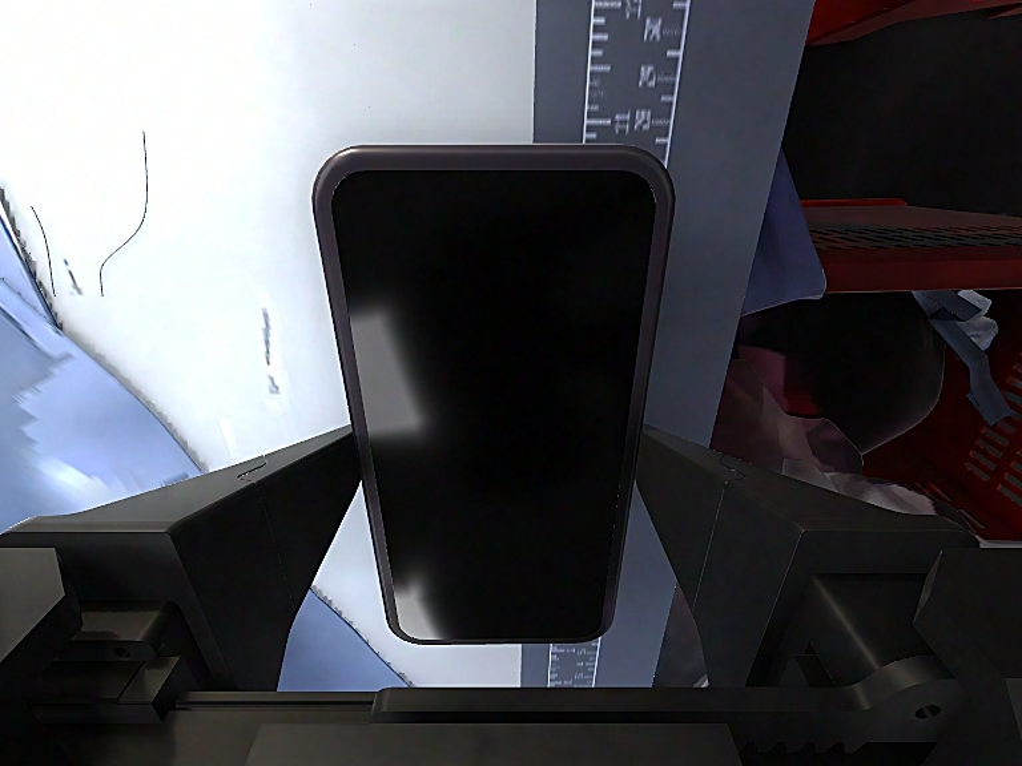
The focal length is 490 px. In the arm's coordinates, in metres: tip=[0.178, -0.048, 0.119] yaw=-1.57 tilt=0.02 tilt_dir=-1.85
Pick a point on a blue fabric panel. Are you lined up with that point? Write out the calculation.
Blue fabric panel: pixel (12, 252)
Spot straight below the gripper: (504, 393)
Error right in the image ≈ -0.143 m
Error up in the image ≈ 0.050 m
Image right, in the arm's axes = (cos(yaw), sin(yaw)) = (cos(-1.57), sin(-1.57)) = (0.001, -1.000)
Image up, in the arm's axes = (-sin(yaw), cos(yaw)) = (1.000, 0.001)
Move = error right × image right + error up × image up = -0.143 × (0.001, -1.000) + 0.050 × (1.000, 0.001) = (0.050, 0.143) m
New position = tip + move = (0.178, -0.048) + (0.050, 0.143) = (0.228, 0.095) m
Distance to move = √(0.050² + 0.143²) = 0.151 m
Lined up (within 0.02 m)? 0.151 ≥ 0.02, so no
